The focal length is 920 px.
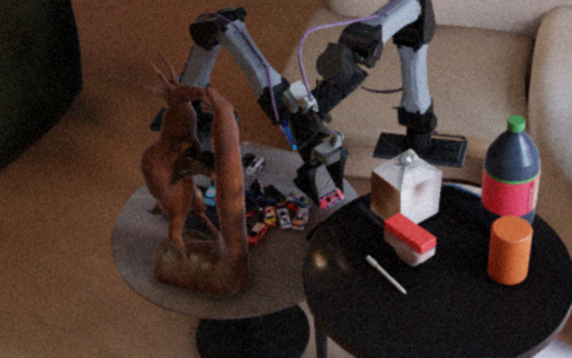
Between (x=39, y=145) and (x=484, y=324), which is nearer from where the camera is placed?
(x=484, y=324)

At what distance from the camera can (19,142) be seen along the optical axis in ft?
9.888

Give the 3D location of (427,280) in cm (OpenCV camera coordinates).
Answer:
(26.4, 18.9, 171.5)

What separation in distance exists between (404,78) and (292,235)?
0.452 metres

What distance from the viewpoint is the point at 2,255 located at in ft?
8.956

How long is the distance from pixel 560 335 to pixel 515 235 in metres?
0.816

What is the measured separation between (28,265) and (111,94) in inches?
35.68

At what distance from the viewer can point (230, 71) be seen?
3.455 m

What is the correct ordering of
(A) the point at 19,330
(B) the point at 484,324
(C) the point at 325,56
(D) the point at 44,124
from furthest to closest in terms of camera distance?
1. (D) the point at 44,124
2. (A) the point at 19,330
3. (C) the point at 325,56
4. (B) the point at 484,324

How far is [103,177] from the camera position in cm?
299.5

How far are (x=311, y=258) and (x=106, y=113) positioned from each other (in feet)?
5.586

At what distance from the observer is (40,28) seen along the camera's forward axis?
2.968 metres

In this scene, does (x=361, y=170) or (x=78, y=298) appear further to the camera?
(x=361, y=170)

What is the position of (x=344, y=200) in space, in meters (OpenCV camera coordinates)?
(0.141, 0.052, 2.204)

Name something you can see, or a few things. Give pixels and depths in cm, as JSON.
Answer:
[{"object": "white gift box", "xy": [413, 194], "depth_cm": 177.9}, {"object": "overturned toy car", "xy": [277, 196], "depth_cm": 220.8}, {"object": "red beige block", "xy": [420, 247], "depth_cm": 168.6}, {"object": "reddish-brown statue", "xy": [164, 171], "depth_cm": 185.7}, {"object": "orange cylinder", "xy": [509, 258], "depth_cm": 164.6}]

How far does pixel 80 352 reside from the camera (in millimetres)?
2406

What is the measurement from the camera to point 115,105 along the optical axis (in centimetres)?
332.6

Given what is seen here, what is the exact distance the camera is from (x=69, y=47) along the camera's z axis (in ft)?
10.240
